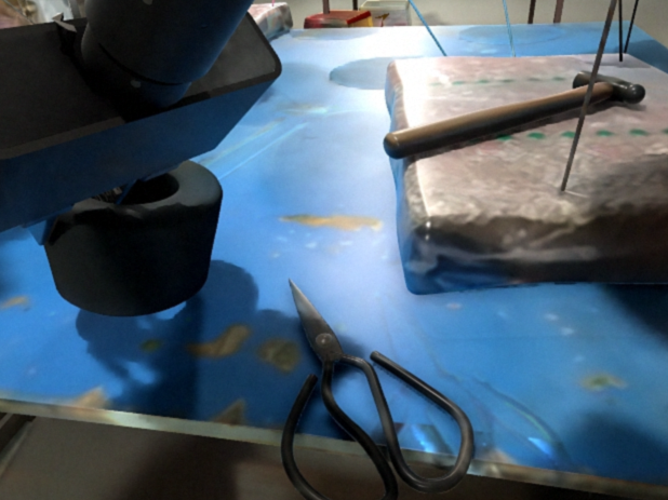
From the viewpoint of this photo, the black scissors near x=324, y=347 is 32.6 centimetres away.
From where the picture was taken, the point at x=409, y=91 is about 63.9 centimetres away.
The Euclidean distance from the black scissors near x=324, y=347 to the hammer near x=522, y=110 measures 31.1 centimetres.
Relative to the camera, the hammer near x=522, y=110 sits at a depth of 48.8 centimetres.
